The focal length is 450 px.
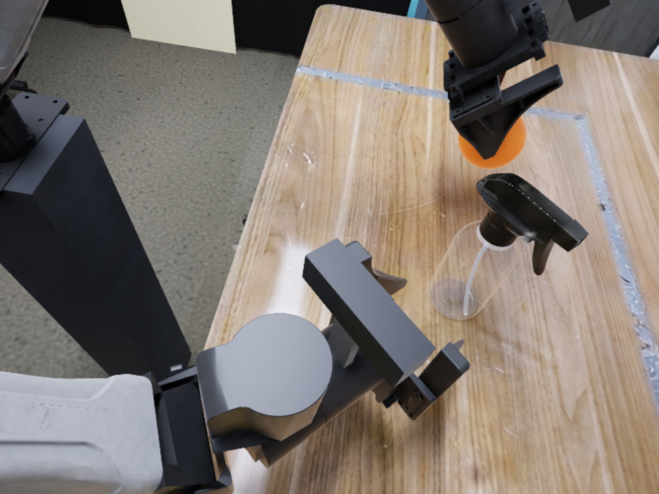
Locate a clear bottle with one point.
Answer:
[474, 286]

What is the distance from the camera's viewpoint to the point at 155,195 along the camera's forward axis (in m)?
1.64

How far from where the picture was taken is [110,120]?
6.053 ft

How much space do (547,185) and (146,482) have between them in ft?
1.90

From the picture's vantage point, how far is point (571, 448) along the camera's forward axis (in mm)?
412

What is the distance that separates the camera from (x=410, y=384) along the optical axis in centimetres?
34.6

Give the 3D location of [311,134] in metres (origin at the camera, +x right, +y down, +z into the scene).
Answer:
(-0.025, -0.158, 0.623)

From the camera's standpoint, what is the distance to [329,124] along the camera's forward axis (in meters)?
0.64

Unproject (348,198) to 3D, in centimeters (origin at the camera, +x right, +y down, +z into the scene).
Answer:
(2.4, -6.1, 56.2)

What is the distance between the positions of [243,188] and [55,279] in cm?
103.8

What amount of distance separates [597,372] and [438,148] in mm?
340

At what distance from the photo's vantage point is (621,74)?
30.69 inches

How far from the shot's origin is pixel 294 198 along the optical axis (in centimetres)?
55.4

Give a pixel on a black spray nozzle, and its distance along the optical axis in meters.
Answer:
(527, 213), 0.344 meters

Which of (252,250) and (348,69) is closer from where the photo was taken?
(252,250)

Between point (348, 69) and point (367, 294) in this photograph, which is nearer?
point (367, 294)

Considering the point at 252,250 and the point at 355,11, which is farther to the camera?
the point at 355,11

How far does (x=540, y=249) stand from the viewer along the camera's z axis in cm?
34.8

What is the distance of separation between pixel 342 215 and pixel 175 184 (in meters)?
1.30
